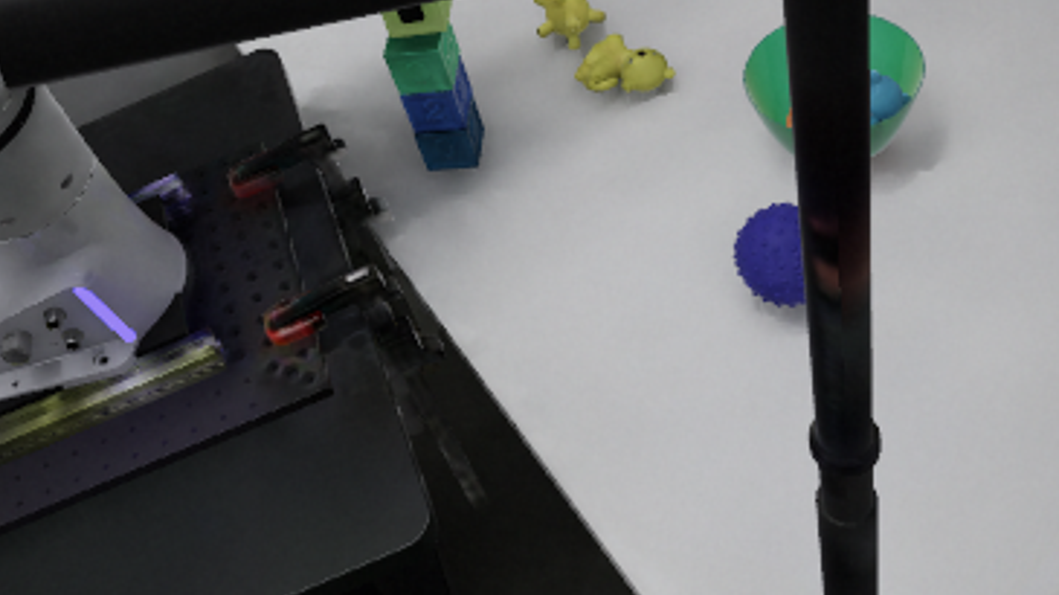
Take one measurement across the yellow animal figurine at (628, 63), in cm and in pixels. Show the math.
Physical size: about 8.8 cm
Edge pixels: (580, 63), (667, 63)
Size in pixels = 667 - 580 = 87 px
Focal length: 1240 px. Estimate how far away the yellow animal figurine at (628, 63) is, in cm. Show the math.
Depth = focal length * physical size / size in pixels = 1240 * 8.8 / 87 = 125.4 cm
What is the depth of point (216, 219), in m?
1.132
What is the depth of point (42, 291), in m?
0.967
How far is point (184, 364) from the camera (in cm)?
99.4
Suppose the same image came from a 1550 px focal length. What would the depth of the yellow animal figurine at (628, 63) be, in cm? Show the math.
Depth = focal length * physical size / size in pixels = 1550 * 8.8 / 87 = 156.8 cm
